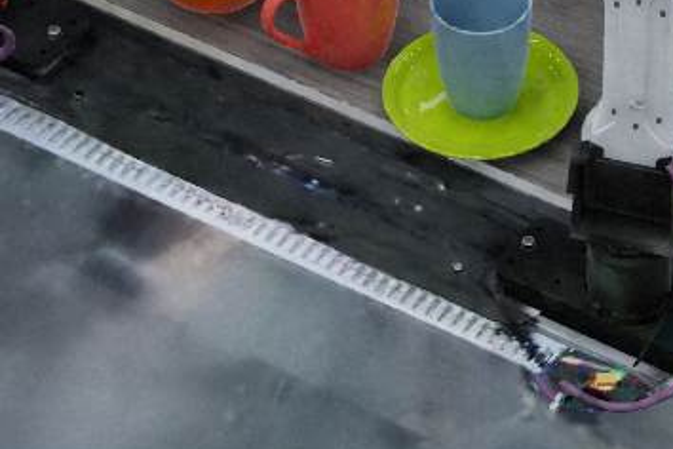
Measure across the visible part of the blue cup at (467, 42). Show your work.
True span ≈ 7.2 cm
Endpoints: (433, 42), (528, 42)
Span in pixels = 528 − 433 = 95 px
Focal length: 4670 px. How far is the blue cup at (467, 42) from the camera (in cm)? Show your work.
Depth = focal length × true span / span in pixels = 4670 × 7.2 / 95 = 353.9 cm
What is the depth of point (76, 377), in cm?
341.7
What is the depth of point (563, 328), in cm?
345.6
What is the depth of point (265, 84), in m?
3.658
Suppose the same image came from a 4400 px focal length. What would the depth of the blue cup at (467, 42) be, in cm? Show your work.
Depth = focal length × true span / span in pixels = 4400 × 7.2 / 95 = 333.5 cm
